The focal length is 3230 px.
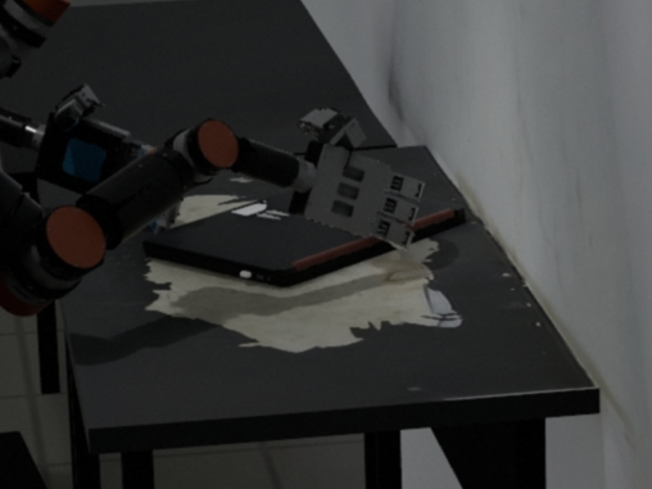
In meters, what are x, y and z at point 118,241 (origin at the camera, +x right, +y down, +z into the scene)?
(-0.258, -0.003, 4.030)

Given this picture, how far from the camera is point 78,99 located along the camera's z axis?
14.758ft

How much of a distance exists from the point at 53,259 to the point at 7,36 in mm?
919

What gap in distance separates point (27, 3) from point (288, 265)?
0.750 m

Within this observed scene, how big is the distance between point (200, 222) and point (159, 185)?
1.431 ft

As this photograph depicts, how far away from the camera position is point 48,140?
15.017ft

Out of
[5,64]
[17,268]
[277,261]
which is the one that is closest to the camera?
[17,268]

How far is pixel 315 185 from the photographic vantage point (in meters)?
4.210

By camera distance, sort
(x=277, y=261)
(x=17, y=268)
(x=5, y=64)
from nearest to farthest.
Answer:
(x=17, y=268), (x=277, y=261), (x=5, y=64)

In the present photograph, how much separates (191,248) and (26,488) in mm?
497

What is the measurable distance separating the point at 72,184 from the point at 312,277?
0.455m

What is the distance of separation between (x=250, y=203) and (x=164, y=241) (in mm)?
218

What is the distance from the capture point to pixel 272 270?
427.3 centimetres

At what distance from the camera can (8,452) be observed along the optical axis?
15.710 feet

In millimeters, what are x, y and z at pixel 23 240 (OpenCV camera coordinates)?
(-375, -5, 4011)

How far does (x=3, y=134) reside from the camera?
15.061ft

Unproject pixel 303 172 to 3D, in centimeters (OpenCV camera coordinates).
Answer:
(-2.9, -9.3, 419.5)

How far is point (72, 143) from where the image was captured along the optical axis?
4564mm

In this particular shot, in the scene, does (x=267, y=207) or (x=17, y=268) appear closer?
(x=17, y=268)

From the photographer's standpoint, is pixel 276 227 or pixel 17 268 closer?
pixel 17 268

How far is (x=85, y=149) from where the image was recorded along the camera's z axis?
456.0 centimetres

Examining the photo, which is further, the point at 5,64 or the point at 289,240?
the point at 5,64

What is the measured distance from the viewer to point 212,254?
434.8 centimetres
